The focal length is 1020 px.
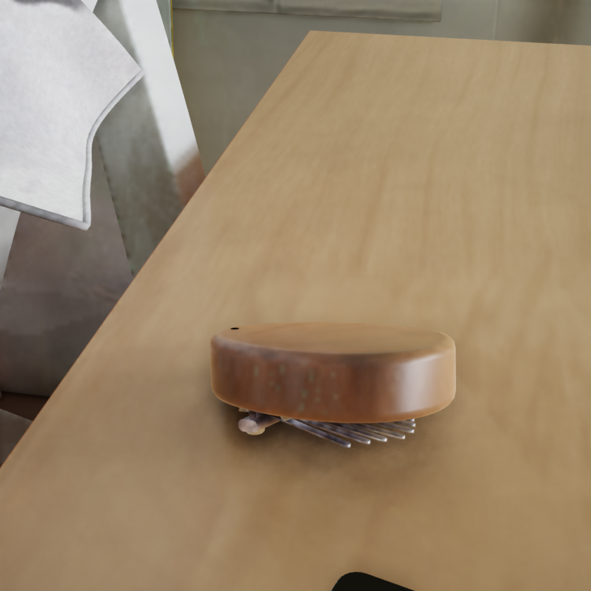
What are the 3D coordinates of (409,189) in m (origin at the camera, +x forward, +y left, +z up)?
(0.435, -0.049, 0.045)

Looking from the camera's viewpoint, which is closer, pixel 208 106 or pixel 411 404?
pixel 411 404

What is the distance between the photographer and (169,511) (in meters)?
0.25

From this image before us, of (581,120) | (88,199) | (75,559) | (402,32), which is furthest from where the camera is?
(402,32)

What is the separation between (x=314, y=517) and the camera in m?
0.25

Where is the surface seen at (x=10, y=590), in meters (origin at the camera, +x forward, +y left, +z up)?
(0.228, 0.064, -0.066)

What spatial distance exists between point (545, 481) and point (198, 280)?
0.486 ft

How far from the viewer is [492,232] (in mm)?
397

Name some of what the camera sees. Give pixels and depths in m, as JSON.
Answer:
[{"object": "brown wooden thumb piano", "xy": [334, 358], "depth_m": 0.250}]

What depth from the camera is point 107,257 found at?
58.49 inches

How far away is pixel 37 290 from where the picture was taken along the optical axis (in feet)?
5.02

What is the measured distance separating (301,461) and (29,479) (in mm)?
71

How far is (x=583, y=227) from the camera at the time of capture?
403 millimetres

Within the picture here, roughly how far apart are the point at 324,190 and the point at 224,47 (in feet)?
3.35

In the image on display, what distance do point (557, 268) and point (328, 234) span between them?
87mm

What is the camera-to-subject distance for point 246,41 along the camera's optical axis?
1394 millimetres

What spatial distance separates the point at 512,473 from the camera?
0.873ft

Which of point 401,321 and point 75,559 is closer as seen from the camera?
point 75,559
